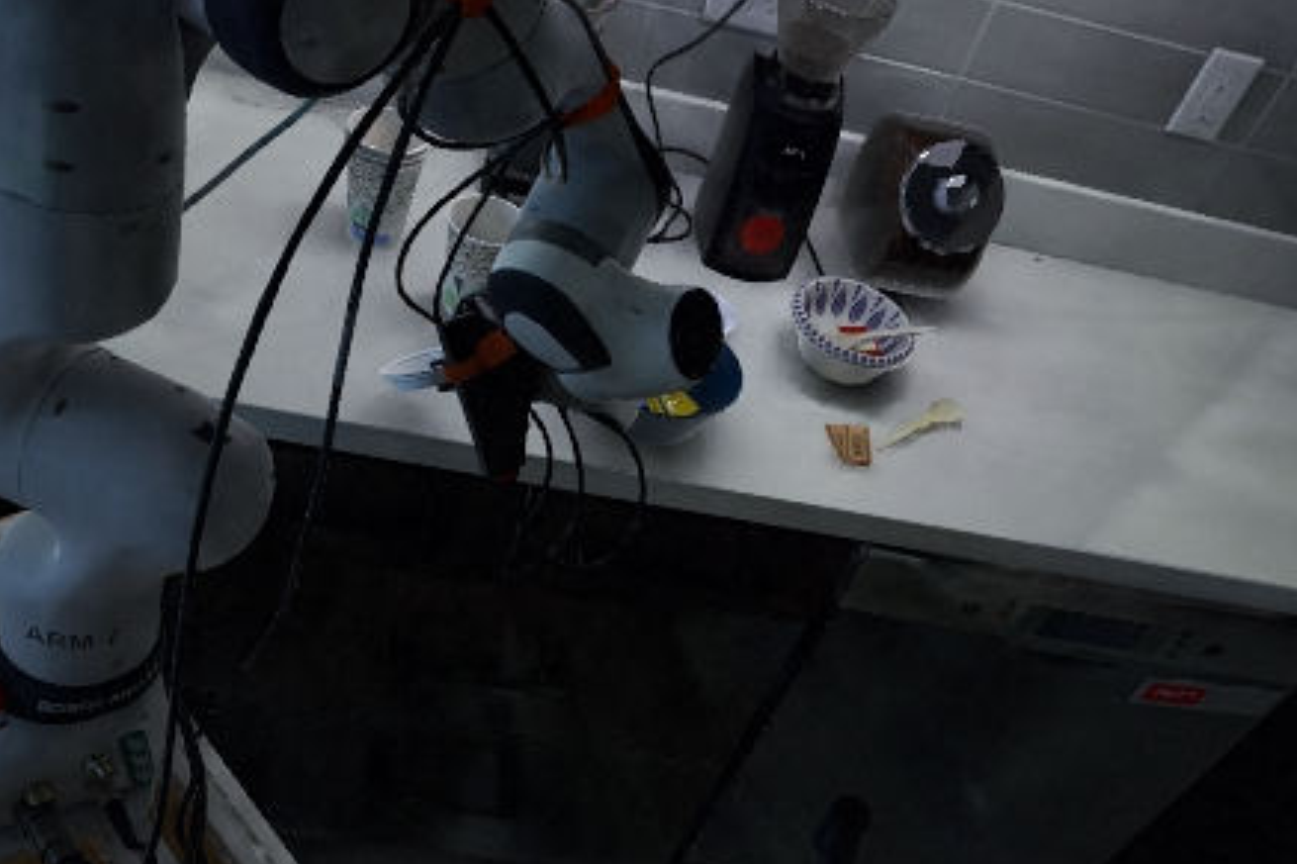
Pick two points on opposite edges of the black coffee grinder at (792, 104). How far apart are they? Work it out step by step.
Physical size: about 32.7 cm
Edges: (725, 275), (830, 9)
Size in pixels = sqrt((830 - 725)^2 + (275 - 9)^2) = 286 px
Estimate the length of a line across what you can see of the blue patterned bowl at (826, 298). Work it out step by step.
Physical size: about 15.0 cm
Edges: (798, 287), (910, 354)
Size in pixels = sqrt((910 - 798)^2 + (354 - 287)^2) = 131 px
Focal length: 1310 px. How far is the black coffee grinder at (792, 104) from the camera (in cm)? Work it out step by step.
Distance from the camera = focal length * physical size / size in pixels = 1310 * 32.7 / 286 = 149.8 cm
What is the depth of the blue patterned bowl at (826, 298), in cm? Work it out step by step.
Distance from the camera = focal length * physical size / size in pixels = 1310 * 15.0 / 131 = 150.0 cm
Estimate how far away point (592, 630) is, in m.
1.537
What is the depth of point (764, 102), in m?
1.481
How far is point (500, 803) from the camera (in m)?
1.785
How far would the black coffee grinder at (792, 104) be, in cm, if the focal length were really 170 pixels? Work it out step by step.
Distance from the camera = focal length * physical size / size in pixels = 170 * 32.7 / 286 = 19.4 cm
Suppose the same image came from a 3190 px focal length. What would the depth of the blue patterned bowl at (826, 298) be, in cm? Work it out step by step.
Distance from the camera = focal length * physical size / size in pixels = 3190 * 15.0 / 131 = 365.3 cm
